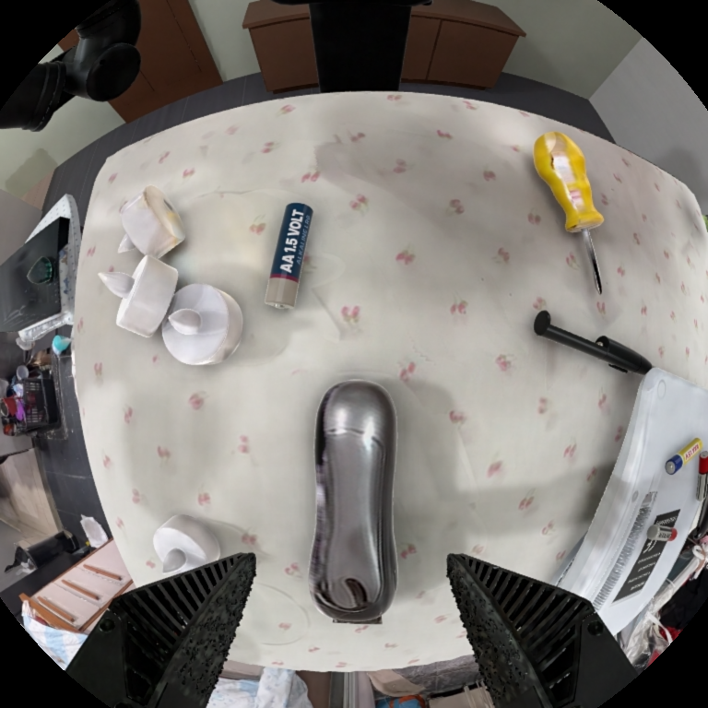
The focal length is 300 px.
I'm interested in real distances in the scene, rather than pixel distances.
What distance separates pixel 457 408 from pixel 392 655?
0.613ft

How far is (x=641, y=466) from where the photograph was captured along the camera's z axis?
99 mm

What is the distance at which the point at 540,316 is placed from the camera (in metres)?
0.128

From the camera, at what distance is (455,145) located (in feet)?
0.452

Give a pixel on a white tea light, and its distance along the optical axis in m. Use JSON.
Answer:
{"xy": [195, 315], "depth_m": 0.112}

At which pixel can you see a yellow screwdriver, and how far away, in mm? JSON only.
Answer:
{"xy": [556, 159], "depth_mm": 112}

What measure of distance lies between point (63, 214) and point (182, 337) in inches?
34.94

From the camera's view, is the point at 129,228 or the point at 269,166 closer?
the point at 129,228

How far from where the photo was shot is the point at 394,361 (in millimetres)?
134

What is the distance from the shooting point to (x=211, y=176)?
5.40 inches

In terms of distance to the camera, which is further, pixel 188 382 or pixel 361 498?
pixel 188 382

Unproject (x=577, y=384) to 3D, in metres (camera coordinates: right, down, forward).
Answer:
(0.127, 0.018, 0.134)

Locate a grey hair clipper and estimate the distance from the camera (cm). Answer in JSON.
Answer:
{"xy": [358, 421], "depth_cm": 10.7}

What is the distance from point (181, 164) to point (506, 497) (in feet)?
0.902

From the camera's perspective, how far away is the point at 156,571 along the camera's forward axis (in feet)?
0.428

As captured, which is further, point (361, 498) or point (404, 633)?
point (404, 633)

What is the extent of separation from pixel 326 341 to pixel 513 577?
119 millimetres

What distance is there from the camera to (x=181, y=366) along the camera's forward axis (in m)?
0.134

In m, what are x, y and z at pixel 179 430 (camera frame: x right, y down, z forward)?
(-0.092, 0.040, 0.133)

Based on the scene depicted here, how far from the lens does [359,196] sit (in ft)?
0.448
